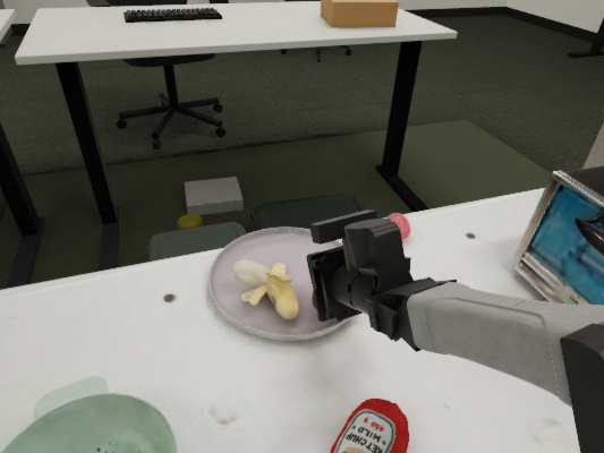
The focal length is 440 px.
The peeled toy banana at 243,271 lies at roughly 0.70 m from the camera.
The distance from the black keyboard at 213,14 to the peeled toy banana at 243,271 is 1.39 m.
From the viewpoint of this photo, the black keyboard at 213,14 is 1.72 m away.
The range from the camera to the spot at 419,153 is 2.47 m.
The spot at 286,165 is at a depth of 2.30 m.
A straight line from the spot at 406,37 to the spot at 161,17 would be 0.93 m long.
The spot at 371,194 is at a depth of 2.11 m.
